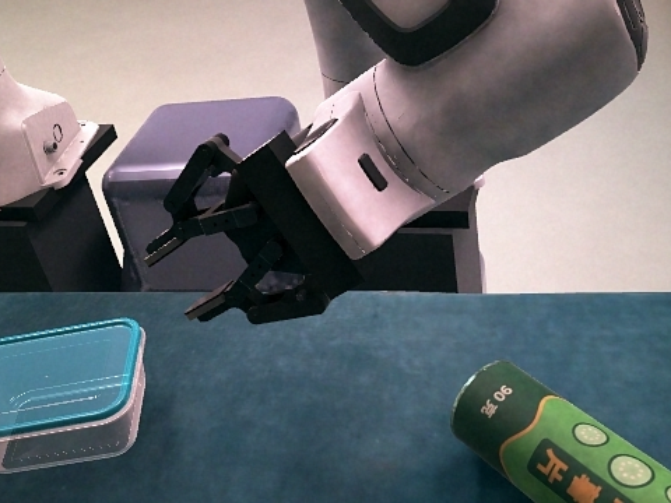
As the crow flies, pixel (270, 231) to the teal lid at (52, 398) is 228 mm.
The camera is separated from pixel (392, 2) by 418 mm.
The estimated depth of the clear plastic container at (52, 440) from the camera is 615 mm.
The distance of pixel (364, 183) from the clear plastic container at (52, 440) is about 336 mm.
